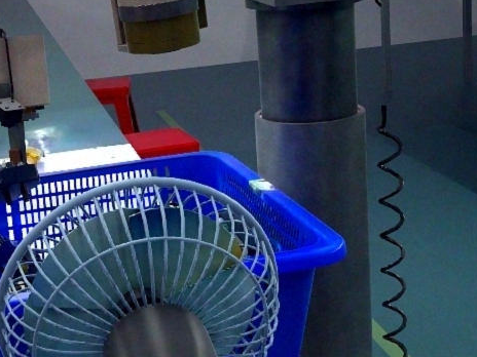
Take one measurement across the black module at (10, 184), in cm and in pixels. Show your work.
Real span ≈ 5.0 cm
Opposite edges: (10, 161), (10, 204)
Span in the image = 204 − 161 = 43 px
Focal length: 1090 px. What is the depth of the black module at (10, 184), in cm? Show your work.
Depth = focal length × real span ÷ span in the image = 1090 × 5.0 ÷ 43 = 126.7 cm
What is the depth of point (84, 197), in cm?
86.6
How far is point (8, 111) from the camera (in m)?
1.206
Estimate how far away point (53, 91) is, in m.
2.872
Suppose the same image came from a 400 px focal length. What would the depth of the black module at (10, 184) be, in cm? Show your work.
Depth = focal length × real span ÷ span in the image = 400 × 5.0 ÷ 43 = 46.5 cm
